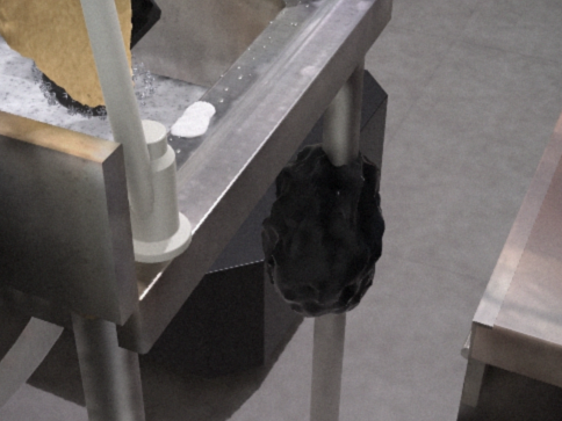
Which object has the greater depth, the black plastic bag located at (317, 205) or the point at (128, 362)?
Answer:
The black plastic bag located at (317, 205), by depth.
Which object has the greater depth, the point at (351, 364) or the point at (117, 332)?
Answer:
The point at (351, 364), by depth.
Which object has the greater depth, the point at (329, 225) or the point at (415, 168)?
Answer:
The point at (415, 168), by depth.
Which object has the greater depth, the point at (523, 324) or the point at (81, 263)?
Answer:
The point at (81, 263), by depth.
